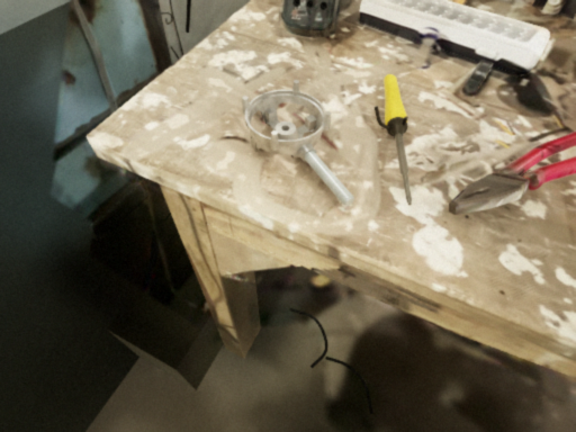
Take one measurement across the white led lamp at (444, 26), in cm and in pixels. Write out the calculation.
True size ≈ 24.7 cm
Edge pixels: (361, 3), (542, 54)
Size in the image = √((542 − 361)² + (54 − 3)²) = 188 px
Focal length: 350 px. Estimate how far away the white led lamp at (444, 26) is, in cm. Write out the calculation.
Distance from the camera = focal length × true size ÷ size in the image = 350 × 24.7 ÷ 188 = 46.0 cm
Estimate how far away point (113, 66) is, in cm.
49.2
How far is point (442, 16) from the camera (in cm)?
48.1
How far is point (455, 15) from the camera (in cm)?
48.4
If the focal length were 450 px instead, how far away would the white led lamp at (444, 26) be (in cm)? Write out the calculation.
Distance from the camera = focal length × true size ÷ size in the image = 450 × 24.7 ÷ 188 = 59.1 cm
